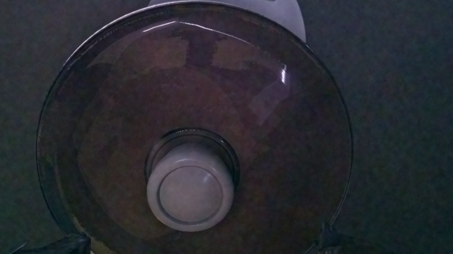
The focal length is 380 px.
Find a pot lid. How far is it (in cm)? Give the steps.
Pixel: (158, 156)
Edge pixels: (34, 149), (353, 149)
Size in pixels = 353 - 34 = 319 px
Real size ≈ 11.2 cm
Depth = focal length * real size / size in pixels = 380 * 11.2 / 319 = 13.3 cm
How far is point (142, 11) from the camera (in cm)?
12.7
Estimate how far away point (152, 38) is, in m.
0.12
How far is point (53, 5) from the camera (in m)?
0.19
